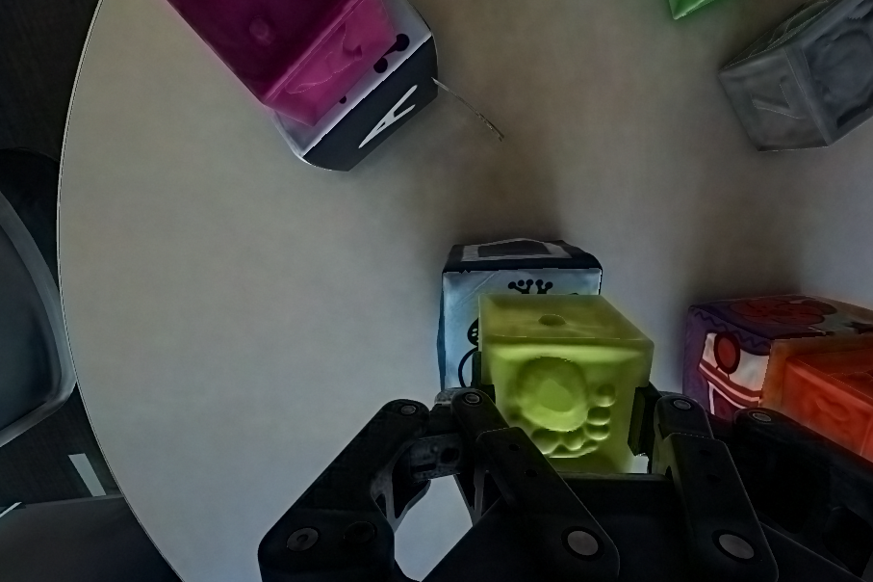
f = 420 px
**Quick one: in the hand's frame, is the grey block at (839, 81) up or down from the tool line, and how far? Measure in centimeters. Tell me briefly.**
That's 11.8 centimetres up, gripper frame.

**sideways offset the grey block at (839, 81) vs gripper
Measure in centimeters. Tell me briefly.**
14.5 centimetres to the right.

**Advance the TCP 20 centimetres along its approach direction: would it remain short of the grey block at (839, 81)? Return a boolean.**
false

